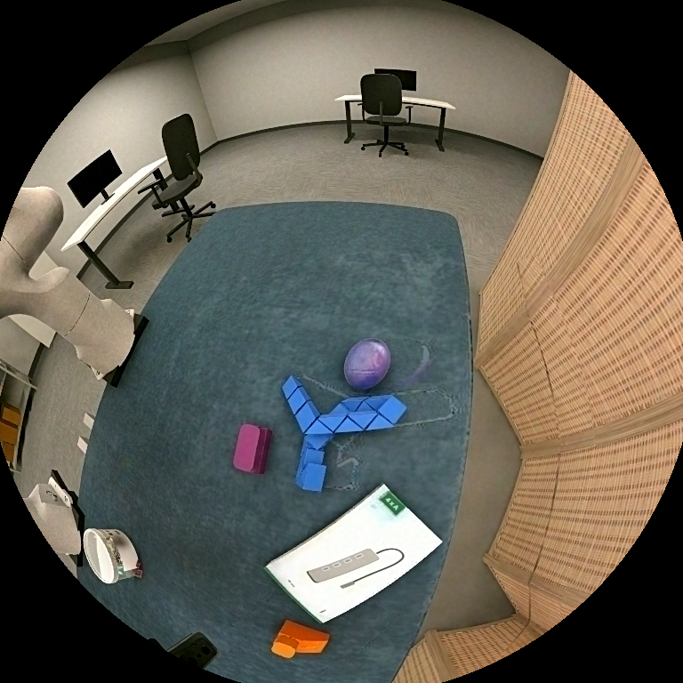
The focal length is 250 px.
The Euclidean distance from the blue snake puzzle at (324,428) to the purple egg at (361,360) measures 9.3 centimeters.
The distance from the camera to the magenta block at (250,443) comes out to 27.2 centimeters.
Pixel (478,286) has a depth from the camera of 133.0 centimeters.
